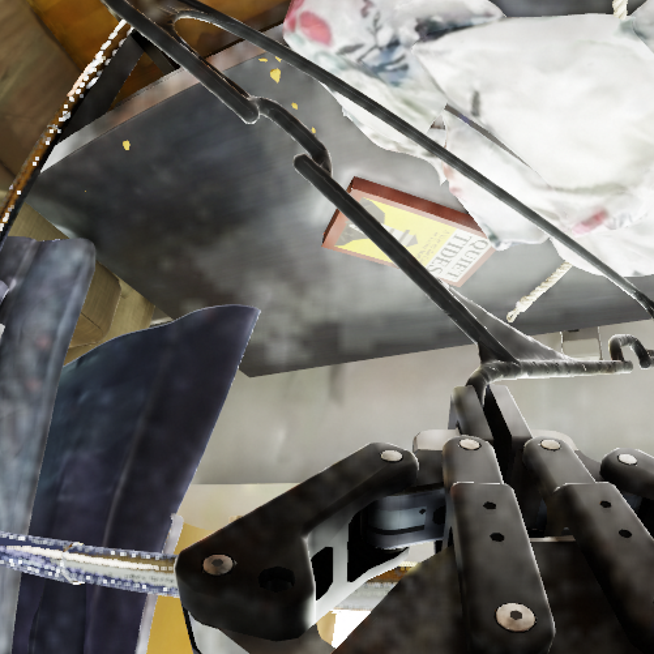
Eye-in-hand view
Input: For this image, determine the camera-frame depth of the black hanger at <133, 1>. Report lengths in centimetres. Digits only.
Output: 20.4
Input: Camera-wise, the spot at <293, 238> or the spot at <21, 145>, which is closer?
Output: spot at <293, 238>
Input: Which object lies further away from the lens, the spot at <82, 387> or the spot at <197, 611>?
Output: spot at <82, 387>
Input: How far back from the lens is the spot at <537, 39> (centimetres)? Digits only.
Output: 36.3
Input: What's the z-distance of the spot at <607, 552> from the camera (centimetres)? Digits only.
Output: 7.4
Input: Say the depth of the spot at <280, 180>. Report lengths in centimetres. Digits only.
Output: 58.4
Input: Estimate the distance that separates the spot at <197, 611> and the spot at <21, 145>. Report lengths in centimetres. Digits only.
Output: 92.7
